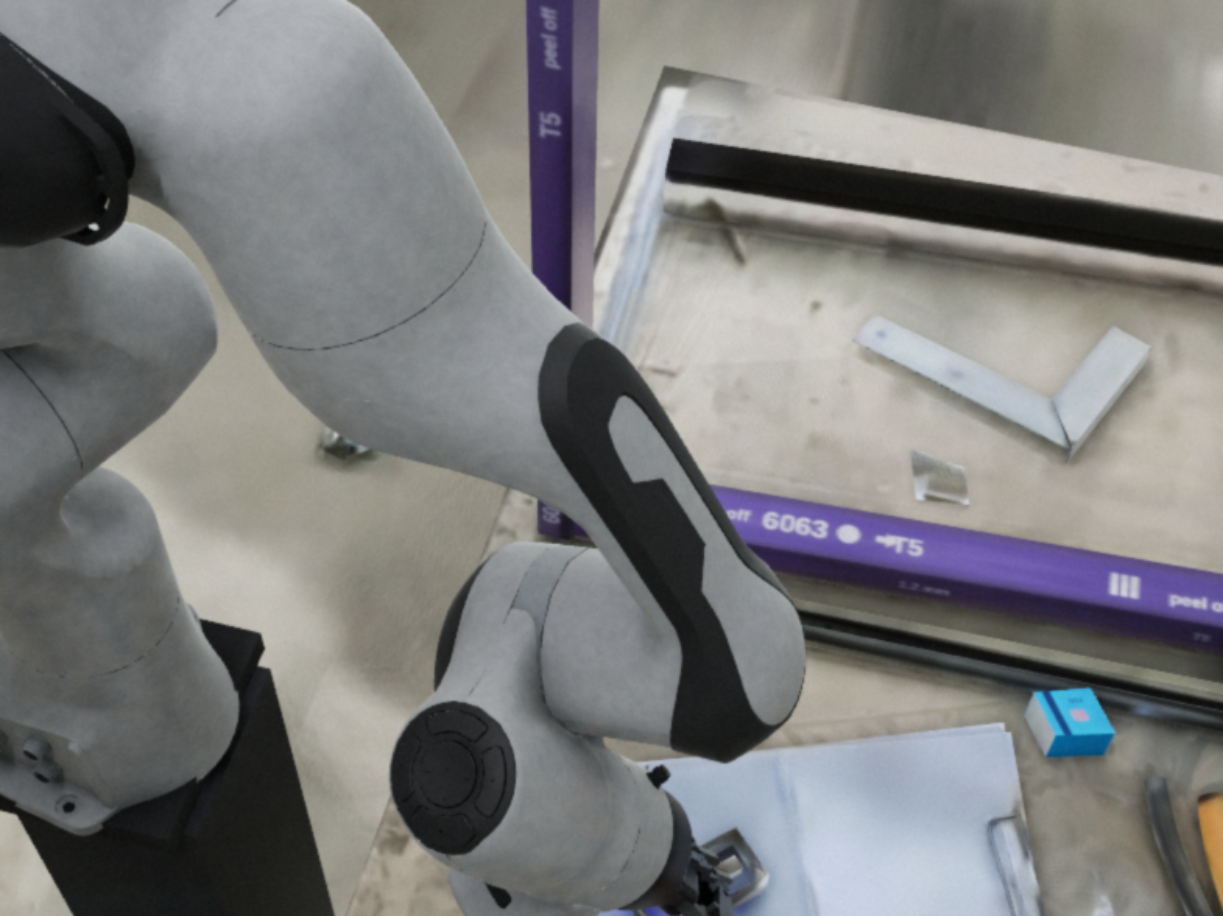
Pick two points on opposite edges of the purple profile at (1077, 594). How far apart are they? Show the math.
Physical size ≈ 5.8 cm
Opposite edges: (1072, 626), (1086, 550)
Size in the image = √((1086 − 1072)² + (626 − 550)²) = 77 px
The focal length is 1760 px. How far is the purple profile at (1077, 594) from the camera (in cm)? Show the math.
Depth = focal length × physical size / size in the image = 1760 × 5.8 / 77 = 132.6 cm
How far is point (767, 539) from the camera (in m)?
1.30
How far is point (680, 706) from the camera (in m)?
0.83
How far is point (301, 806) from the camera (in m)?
1.43
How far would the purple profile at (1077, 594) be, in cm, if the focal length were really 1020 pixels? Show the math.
Depth = focal length × physical size / size in the image = 1020 × 5.8 / 77 = 76.8 cm
